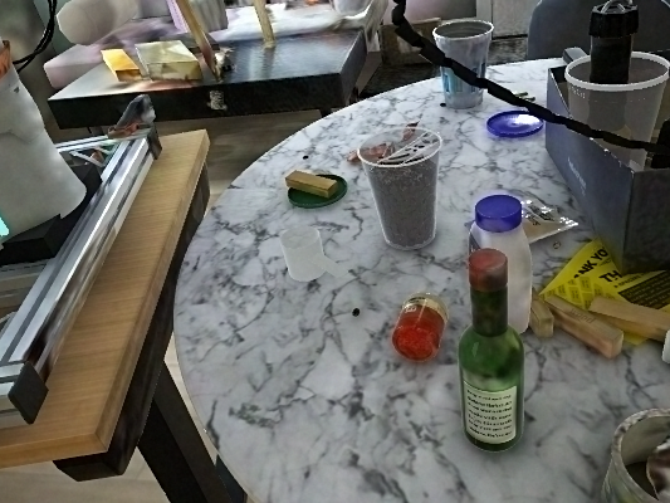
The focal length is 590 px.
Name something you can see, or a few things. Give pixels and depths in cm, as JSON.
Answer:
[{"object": "cup", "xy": [407, 184], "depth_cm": 63.6}, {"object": "wooden plank", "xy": [592, 337], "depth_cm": 52.1}, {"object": "green sauce bottle", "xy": [504, 359], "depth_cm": 40.4}]

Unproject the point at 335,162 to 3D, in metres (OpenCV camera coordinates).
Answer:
(0.000, -0.138, 0.918)

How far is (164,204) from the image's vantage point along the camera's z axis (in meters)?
0.790

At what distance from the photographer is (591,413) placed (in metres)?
0.475

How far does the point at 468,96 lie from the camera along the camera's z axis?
3.228 ft

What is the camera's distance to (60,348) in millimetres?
576

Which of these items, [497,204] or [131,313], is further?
[131,313]

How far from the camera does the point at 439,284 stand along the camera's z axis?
63.9cm

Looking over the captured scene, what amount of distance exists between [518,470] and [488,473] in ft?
0.075

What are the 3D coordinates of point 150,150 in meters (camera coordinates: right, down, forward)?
(-0.282, -0.155, 0.914)

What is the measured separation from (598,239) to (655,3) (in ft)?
3.024

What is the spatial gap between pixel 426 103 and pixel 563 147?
36.2cm

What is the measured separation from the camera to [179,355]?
0.620 m

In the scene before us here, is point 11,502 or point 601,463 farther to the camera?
point 11,502

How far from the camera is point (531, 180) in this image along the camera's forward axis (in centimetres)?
78.1

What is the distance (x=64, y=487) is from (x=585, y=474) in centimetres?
135.5

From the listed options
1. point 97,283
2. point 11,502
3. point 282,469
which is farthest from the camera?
point 11,502

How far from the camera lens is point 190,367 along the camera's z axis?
60.2 cm
